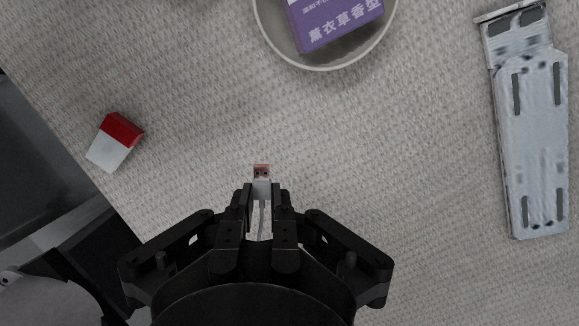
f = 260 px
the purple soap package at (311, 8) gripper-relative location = 0.039 m to the right, 0.136 m up and 0.064 m forward
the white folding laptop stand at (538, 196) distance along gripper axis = 0.100 m
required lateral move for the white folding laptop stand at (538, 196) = Right
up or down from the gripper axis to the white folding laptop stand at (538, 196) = Down
